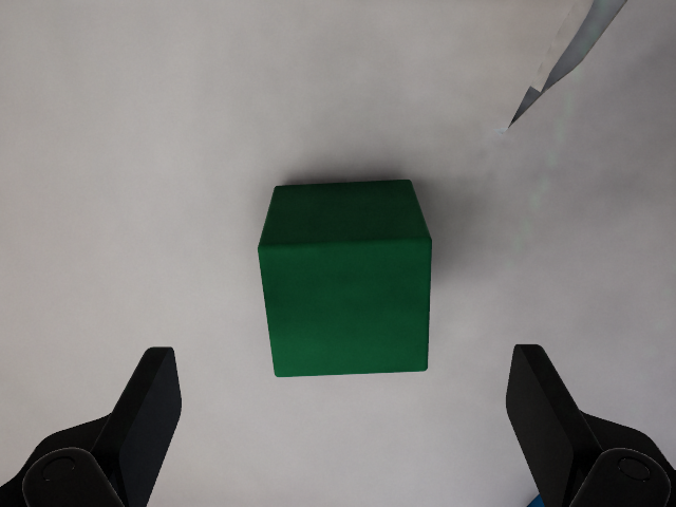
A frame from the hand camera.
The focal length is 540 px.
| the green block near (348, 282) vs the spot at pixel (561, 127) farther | The spot at pixel (561, 127) |
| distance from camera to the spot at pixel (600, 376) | 240 mm |
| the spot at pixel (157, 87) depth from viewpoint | 187 mm |
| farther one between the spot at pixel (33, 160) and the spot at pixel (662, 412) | The spot at pixel (662, 412) |
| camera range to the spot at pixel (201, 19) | 178 mm |
